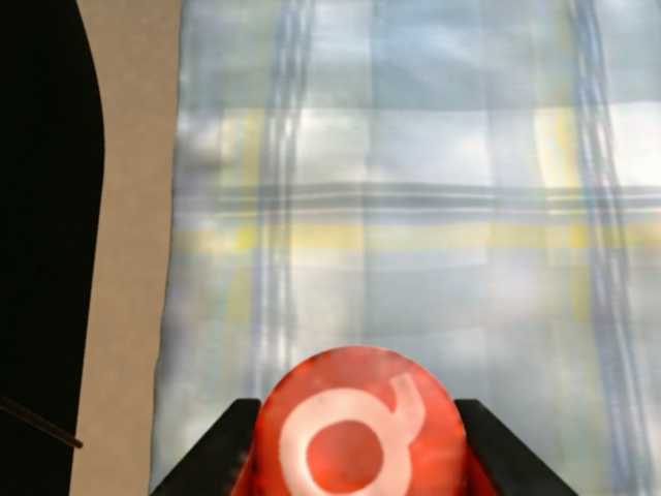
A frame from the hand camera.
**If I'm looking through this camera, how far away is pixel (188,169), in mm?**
Roughly 212 millimeters.

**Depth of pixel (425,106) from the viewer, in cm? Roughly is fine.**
Roughly 22 centimeters.

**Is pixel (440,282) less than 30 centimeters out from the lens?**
Yes.

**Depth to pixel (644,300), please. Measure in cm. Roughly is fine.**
Roughly 20 centimeters.

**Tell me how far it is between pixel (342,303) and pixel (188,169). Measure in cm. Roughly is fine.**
Roughly 6 centimeters.

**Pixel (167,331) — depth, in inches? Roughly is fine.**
Roughly 8 inches.

